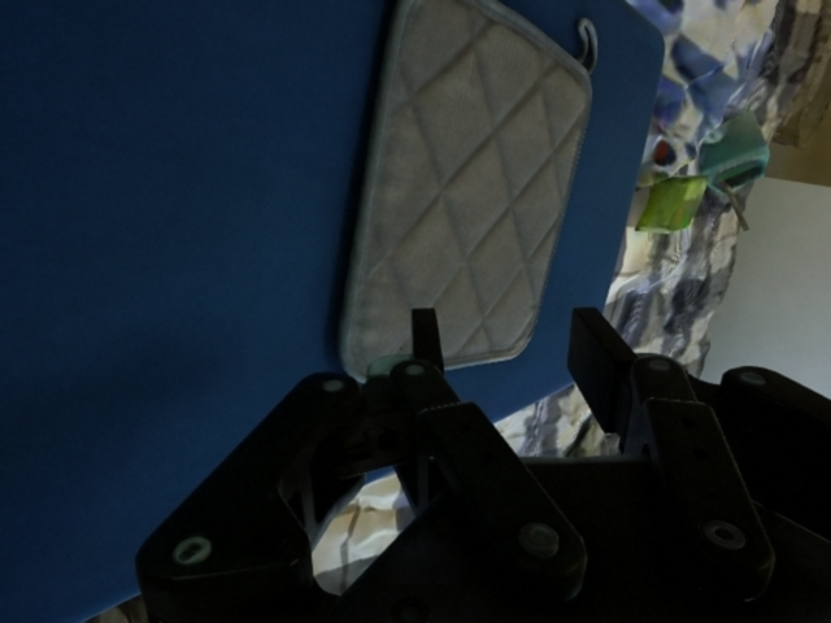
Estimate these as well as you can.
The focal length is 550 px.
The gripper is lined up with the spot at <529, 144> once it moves 5 centimeters right and 4 centimeters up.
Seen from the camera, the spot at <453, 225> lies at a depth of 31 centimeters.
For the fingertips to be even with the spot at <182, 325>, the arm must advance 4 centimeters.
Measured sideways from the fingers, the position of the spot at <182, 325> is 12 centimeters left.
